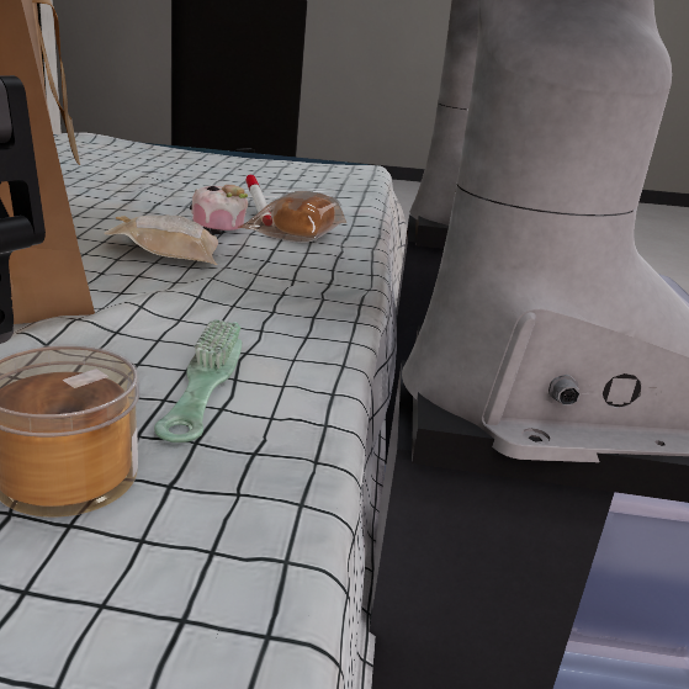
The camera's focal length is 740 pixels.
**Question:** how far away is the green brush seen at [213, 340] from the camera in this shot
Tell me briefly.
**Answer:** About 0.558 m.

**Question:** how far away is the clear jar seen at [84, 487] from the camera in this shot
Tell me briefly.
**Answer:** About 0.378 m.

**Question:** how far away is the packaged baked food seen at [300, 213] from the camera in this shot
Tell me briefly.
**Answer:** About 0.869 m.

